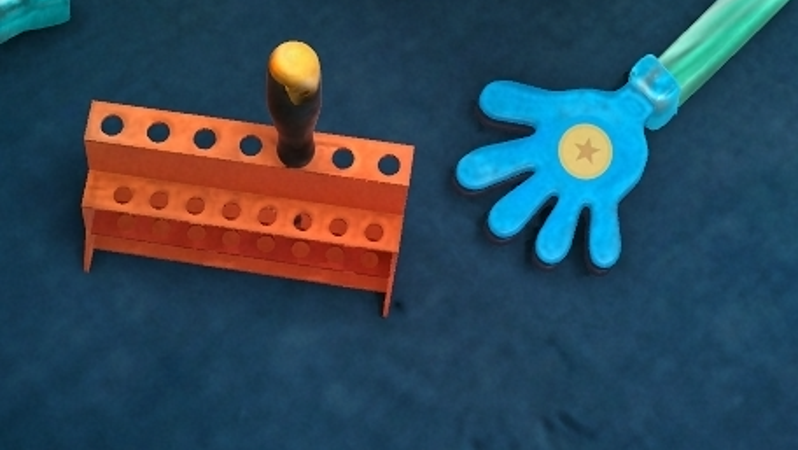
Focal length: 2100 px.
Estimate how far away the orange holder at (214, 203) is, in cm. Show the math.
Real span ≈ 17.4 cm
Edges: (86, 186), (400, 231)
Span in pixels = √((400 - 86)² + (231 - 186)²) = 317 px
Distance from the camera = focal length × real span / span in pixels = 2100 × 17.4 / 317 = 115.3 cm
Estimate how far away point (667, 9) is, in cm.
130.9
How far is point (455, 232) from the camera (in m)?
1.23
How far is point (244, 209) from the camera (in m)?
1.16
